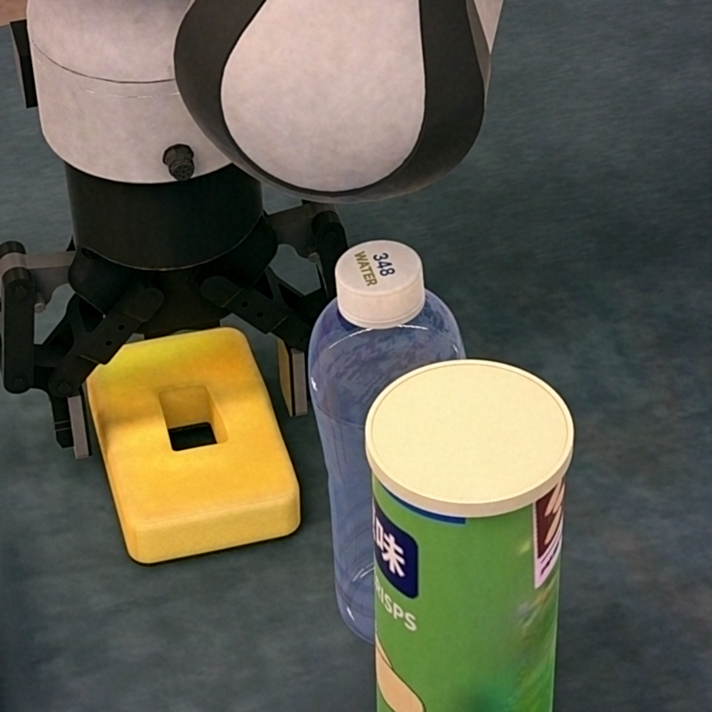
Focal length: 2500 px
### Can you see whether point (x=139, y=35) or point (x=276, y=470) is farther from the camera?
point (x=276, y=470)

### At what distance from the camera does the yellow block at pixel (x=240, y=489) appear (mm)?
1021 mm

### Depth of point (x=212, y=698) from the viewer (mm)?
972 mm

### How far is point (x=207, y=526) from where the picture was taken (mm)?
1017 mm

